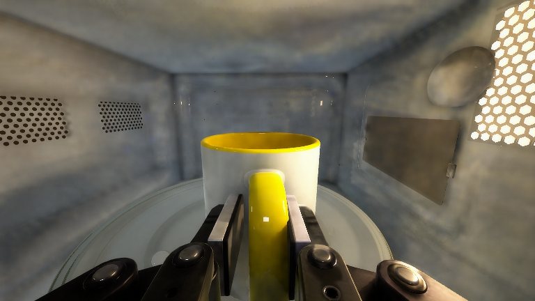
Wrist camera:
If you compare the point at (483,52) and the point at (60,187), the one nearest the gripper jaws is the point at (483,52).
The left-right offset of the point at (86,143) with respect to the end effector is 0.177 m to the left.
The distance from the camera to the point at (86,143) is 0.180 m.
